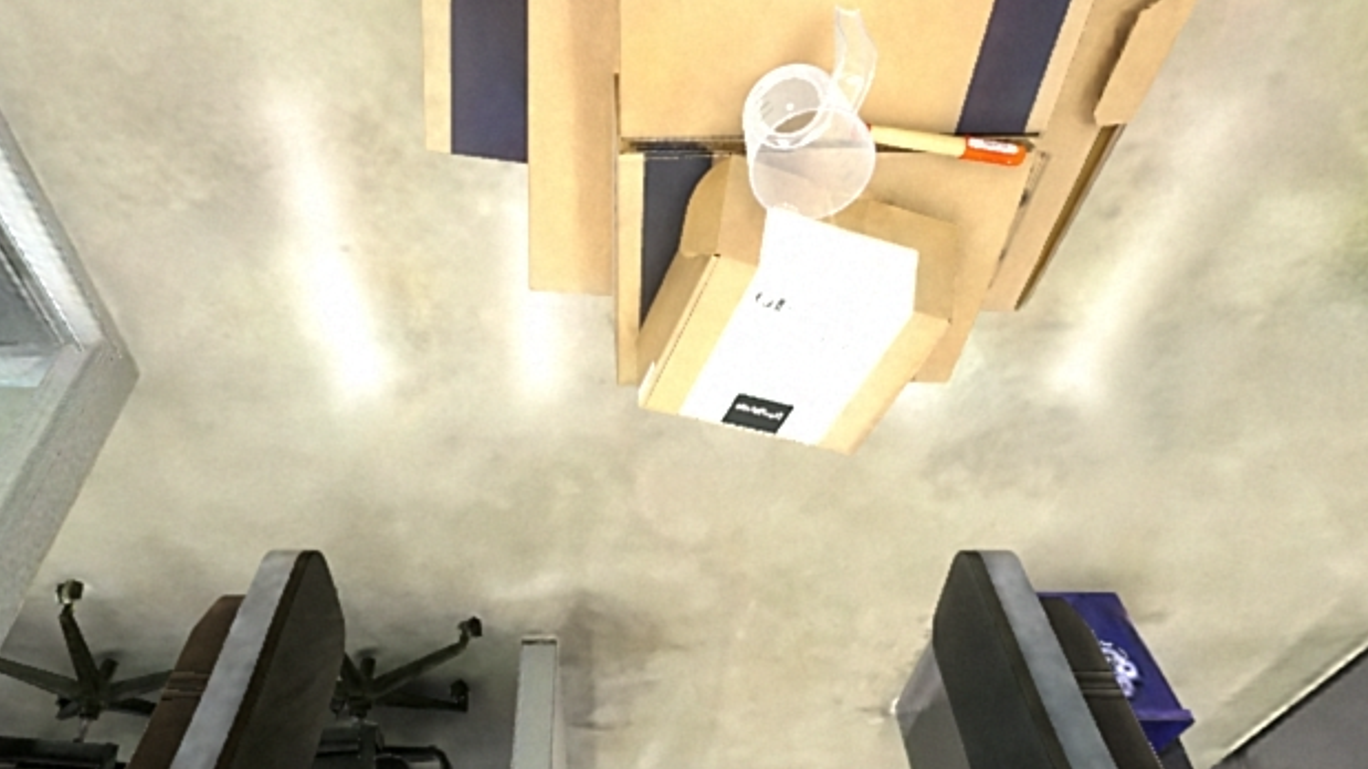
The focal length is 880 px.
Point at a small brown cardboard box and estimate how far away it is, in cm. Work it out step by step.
Position in the image: (832, 336)
Edge pixels: (666, 274), (927, 356)
Apparent size = sqrt((927 - 666)^2 + (356 - 274)^2) = 274 px
True size ≈ 21.6 cm
Distance = focal length * true size / apparent size = 880 * 21.6 / 274 = 69.4 cm
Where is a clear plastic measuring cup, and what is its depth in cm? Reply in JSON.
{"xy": [785, 129], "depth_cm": 64.1}
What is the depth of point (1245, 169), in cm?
149.3
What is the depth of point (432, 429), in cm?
193.8
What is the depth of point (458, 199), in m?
1.511
